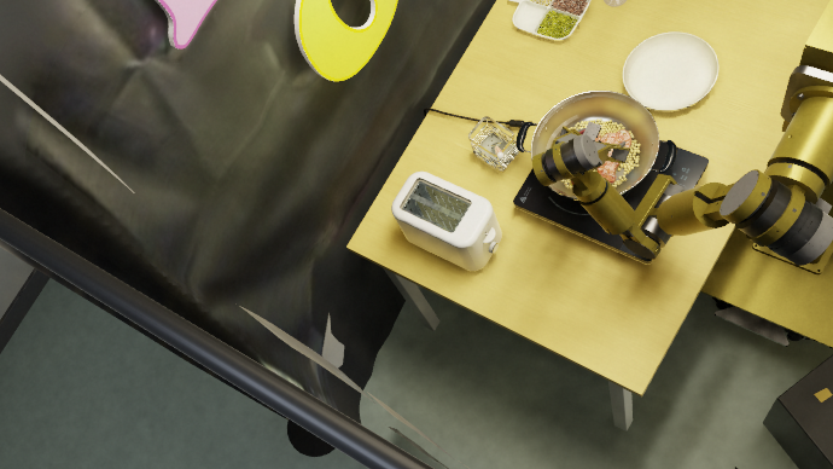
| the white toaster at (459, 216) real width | 27 centimetres. |
